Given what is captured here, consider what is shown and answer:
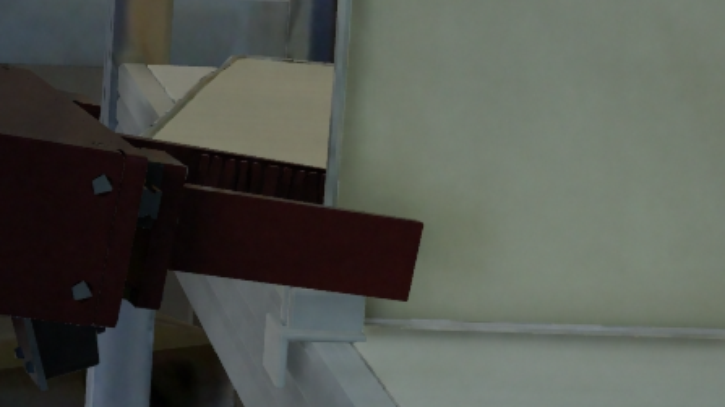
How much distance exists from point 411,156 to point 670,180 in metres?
0.078

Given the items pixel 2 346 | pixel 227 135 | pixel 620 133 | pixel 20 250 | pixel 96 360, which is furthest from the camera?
pixel 2 346

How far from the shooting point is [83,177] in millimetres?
592

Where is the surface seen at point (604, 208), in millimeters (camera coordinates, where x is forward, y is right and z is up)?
(719, 71, -1)

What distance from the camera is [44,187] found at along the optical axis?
589mm

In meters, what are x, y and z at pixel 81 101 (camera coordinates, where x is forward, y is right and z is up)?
(0.715, -0.082, 0.030)

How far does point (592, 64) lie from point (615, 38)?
0.010 metres

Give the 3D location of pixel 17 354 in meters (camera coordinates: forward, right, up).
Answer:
(0.685, -0.097, -0.042)

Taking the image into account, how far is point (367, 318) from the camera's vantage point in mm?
709

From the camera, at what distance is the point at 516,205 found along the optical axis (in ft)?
2.342

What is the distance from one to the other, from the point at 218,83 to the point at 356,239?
41.6 centimetres

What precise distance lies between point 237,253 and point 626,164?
135mm

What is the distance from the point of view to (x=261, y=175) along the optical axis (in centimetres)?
72.9

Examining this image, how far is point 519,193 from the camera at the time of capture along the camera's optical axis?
71.4 cm

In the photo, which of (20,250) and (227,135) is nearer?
(20,250)

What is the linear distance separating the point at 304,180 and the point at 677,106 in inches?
4.45

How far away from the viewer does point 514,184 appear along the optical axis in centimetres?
71.3

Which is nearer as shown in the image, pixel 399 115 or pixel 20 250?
pixel 20 250

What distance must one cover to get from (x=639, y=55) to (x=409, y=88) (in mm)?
69

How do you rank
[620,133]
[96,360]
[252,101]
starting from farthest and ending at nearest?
[252,101] > [620,133] > [96,360]

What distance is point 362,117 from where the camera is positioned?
70.3cm

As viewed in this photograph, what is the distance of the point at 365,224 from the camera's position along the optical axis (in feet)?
2.154
